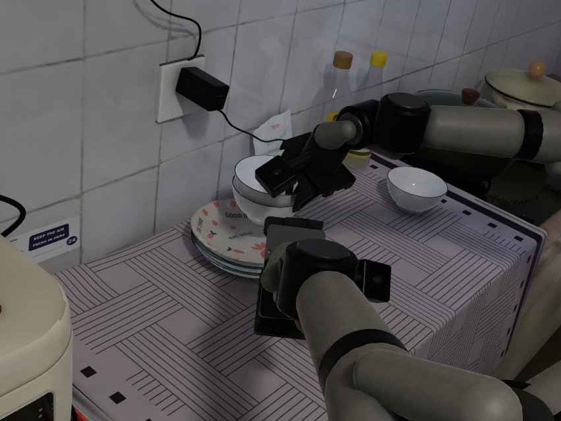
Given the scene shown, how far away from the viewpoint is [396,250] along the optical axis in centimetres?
125.6

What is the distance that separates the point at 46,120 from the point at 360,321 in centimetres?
58.4

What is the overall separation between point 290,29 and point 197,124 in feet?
0.807

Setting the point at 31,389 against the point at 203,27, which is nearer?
the point at 31,389

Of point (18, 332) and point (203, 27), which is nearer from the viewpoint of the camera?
point (18, 332)

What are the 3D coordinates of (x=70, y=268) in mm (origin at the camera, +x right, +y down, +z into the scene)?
(-305, 84, 1060)

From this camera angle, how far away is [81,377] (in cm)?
89.6

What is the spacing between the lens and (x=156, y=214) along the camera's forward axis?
118.1cm

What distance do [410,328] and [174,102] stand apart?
1.597ft

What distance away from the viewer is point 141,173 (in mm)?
1109

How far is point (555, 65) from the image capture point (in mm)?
2535

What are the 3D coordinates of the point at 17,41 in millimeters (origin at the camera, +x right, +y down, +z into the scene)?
(-303, -195, 838)

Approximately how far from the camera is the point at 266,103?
1.291 m

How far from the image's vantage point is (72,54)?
90.7 cm

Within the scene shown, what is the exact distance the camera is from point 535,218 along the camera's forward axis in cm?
159.8

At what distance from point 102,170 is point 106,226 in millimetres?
102

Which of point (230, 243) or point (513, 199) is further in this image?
point (513, 199)
